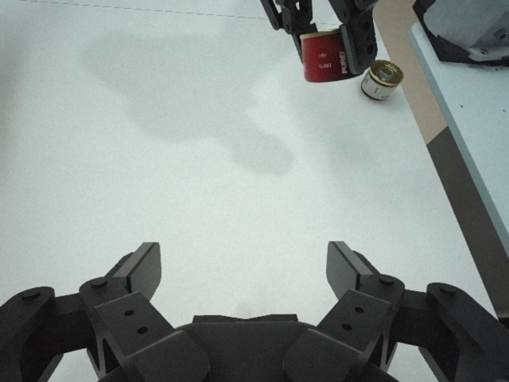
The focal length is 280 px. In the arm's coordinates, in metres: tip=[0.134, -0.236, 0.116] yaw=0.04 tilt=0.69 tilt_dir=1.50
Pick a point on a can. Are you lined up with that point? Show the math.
Can: at (323, 44)
Spot straight below the gripper: (230, 294)
Error right in the picture: about 0.059 m
Error up in the picture: about 0.158 m
Picture right, in the arm's axes = (cos(yaw), sin(yaw)) = (cos(0.04), sin(0.04)) = (0.999, 0.040)
Picture up, in the arm's axes = (-sin(yaw), cos(yaw)) = (-0.040, 0.999)
Move = error right * picture right + error up * picture up = 0.059 * (0.999, 0.040) + 0.158 * (-0.040, 0.999) = (0.053, 0.160) m
New position = tip + move = (0.134, -0.236) + (0.053, 0.160) = (0.187, -0.076) m
Distance to move = sqrt(0.053^2 + 0.160^2) = 0.169 m
Lined up (within 0.02 m)? 0.169 >= 0.02, so no
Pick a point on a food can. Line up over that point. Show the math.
Food can: at (375, 84)
Spot straight below the gripper: (230, 294)
Error right in the picture: about 0.210 m
Error up in the picture: about 0.294 m
Picture right, in the arm's axes = (cos(yaw), sin(yaw)) = (cos(0.04), sin(0.04)) = (0.999, 0.040)
Picture up, in the arm's axes = (-sin(yaw), cos(yaw)) = (-0.040, 0.999)
Move = error right * picture right + error up * picture up = 0.210 * (0.999, 0.040) + 0.294 * (-0.040, 0.999) = (0.198, 0.302) m
New position = tip + move = (0.134, -0.236) + (0.198, 0.302) = (0.332, 0.066) m
Distance to move = sqrt(0.198^2 + 0.302^2) = 0.361 m
Lined up before moving (within 0.02 m)? 0.361 >= 0.02, so no
